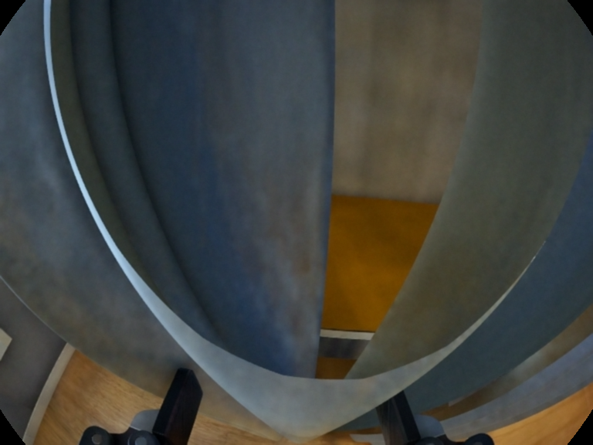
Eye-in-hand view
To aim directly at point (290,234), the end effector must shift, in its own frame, up.
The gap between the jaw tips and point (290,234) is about 6.8 cm.
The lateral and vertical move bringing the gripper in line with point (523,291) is 18.8 cm to the right and 0.9 cm up.
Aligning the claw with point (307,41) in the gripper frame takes 0.9 cm to the right and 14.7 cm up.
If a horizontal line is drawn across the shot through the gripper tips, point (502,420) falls below it.
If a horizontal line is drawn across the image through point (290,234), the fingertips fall below it.
